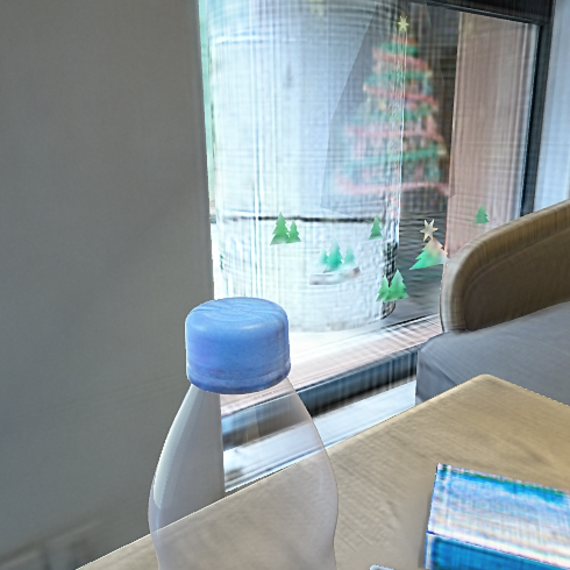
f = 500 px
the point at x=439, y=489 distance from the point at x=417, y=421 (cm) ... 13.1
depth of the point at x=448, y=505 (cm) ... 34.1
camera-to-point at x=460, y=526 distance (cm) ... 32.3
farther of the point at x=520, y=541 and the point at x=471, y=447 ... point at x=471, y=447
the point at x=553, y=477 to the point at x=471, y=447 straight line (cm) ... 6.6
